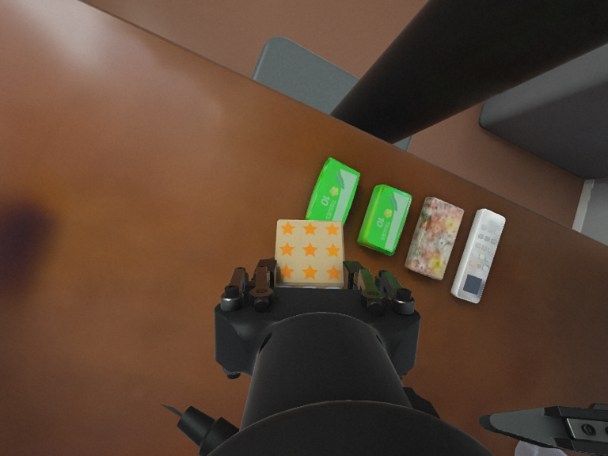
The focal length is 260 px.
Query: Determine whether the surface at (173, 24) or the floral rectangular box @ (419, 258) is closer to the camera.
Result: The floral rectangular box @ (419, 258).
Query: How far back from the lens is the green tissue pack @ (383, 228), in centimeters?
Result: 33.2cm.
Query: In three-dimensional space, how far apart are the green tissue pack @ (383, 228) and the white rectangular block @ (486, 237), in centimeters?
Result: 16.5cm.
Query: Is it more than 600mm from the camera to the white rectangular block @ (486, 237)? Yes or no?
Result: No.
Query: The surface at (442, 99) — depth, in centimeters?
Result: 30.0cm.
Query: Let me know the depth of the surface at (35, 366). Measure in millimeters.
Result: 272mm.
